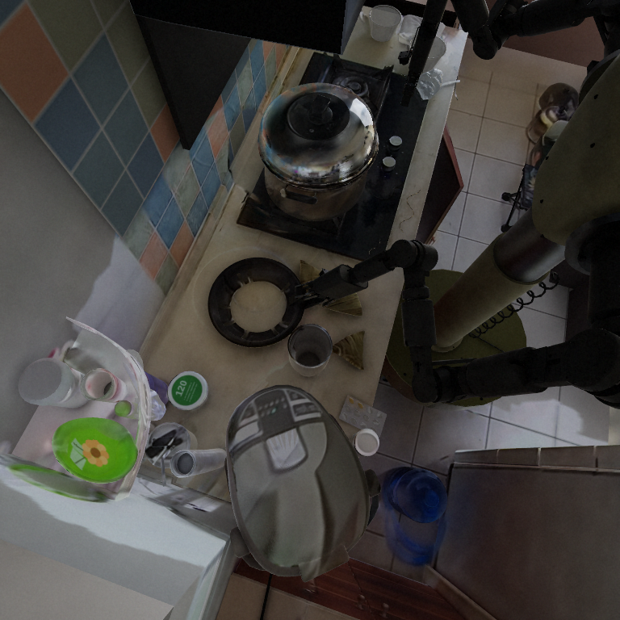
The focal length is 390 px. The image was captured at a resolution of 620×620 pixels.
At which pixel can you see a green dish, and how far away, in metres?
(102, 449), 0.590 metres

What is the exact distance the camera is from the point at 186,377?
0.908 metres

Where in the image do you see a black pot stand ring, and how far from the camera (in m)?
[228,283], 1.082 m

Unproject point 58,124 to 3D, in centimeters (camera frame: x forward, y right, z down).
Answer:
(54.3, -35.1, -25.8)

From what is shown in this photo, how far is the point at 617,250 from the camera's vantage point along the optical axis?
573 mm

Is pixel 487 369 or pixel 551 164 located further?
pixel 551 164

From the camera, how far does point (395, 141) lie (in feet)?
4.126

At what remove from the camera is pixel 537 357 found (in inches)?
23.69

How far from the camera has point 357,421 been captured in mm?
978

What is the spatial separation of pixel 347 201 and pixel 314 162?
18.1 cm

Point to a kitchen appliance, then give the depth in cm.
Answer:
(291, 489), 58.2 cm

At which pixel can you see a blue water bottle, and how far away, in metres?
(412, 504), 1.393 metres

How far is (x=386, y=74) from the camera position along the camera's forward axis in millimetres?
1353

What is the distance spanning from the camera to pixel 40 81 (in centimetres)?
49.7

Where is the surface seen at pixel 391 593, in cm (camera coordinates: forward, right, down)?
(116.3, 24.2, 84.7)

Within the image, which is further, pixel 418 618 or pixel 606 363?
pixel 418 618

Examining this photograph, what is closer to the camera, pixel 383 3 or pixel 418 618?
pixel 418 618

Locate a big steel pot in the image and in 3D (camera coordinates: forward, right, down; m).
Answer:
[310,207], at (1.038, 0.001, -0.272)

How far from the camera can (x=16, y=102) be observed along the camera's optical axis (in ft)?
1.557

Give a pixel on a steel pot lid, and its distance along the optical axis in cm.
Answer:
(328, 137), 91.8 cm

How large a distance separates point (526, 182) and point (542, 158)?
0.731 ft

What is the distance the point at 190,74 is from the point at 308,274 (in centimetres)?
53.3

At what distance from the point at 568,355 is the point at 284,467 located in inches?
17.46
